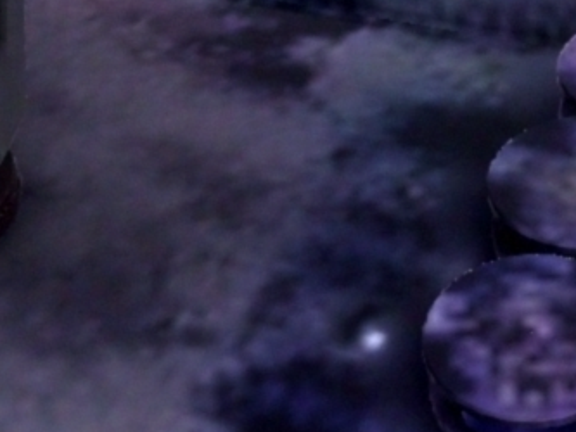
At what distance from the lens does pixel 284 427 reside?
0.186m

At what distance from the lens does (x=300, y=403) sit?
18.9cm

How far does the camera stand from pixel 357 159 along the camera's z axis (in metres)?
0.224

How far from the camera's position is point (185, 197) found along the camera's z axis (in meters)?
0.225

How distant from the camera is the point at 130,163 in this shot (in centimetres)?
23.4

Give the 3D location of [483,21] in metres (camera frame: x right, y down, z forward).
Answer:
(0.035, -0.035, 0.241)

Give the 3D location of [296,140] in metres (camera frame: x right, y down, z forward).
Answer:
(0.001, -0.013, 0.230)

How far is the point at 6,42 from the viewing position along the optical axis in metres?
0.199

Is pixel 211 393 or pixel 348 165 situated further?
pixel 348 165

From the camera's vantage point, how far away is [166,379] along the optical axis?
19.6 cm

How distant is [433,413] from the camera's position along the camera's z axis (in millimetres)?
183

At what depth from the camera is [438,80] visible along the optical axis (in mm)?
236

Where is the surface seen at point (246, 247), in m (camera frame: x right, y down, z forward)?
(-0.006, 0.005, 0.213)

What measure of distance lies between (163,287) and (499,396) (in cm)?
6.3

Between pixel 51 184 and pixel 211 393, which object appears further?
pixel 51 184

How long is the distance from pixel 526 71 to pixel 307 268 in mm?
58

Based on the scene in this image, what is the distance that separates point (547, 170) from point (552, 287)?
24 millimetres

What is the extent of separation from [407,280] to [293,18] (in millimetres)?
76

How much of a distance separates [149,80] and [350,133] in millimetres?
43

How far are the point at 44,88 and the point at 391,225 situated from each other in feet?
0.259
